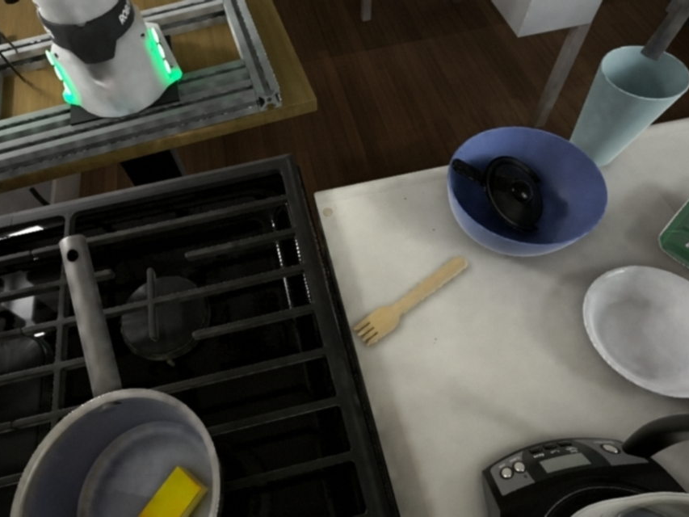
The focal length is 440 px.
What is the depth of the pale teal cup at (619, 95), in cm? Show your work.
True size ~ 8.5 cm
Opposite edges: (596, 71), (647, 125)
Size in pixels = sqrt((647 - 596)**2 + (125 - 71)**2) = 74 px
Distance from the camera = focal length * true size / size in pixels = 440 * 8.5 / 74 = 50.5 cm
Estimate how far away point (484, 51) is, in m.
2.072
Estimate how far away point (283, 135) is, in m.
1.900
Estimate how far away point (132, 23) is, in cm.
61.7
